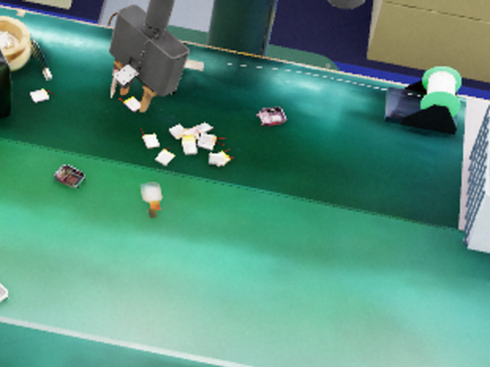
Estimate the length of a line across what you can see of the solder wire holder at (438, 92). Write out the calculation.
Physical size ≈ 10.3 cm
Edges: (418, 127), (427, 71)
Apparent size = √((427 − 418)² + (127 − 71)²) = 57 px
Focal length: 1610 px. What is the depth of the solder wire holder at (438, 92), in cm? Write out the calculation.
Distance = focal length × physical size ÷ apparent size = 1610 × 10.3 ÷ 57 = 290.9 cm
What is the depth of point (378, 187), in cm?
280.8
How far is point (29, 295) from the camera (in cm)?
256.4
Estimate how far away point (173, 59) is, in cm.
270.2
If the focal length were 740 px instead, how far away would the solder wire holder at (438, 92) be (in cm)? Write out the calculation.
Distance = focal length × physical size ÷ apparent size = 740 × 10.3 ÷ 57 = 133.7 cm
